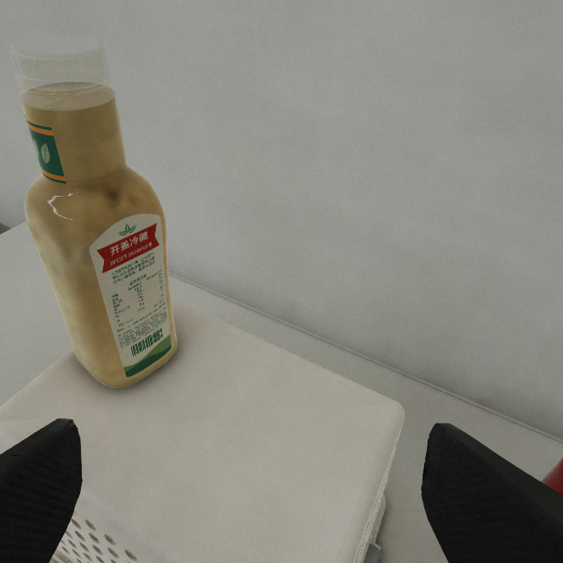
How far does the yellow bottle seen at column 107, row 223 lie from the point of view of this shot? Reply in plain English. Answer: About 220 mm.
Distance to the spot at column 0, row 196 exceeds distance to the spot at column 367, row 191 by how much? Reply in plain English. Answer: The spot at column 0, row 196 is 313 mm farther back.
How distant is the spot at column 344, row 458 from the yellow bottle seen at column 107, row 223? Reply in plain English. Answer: It's about 192 mm.
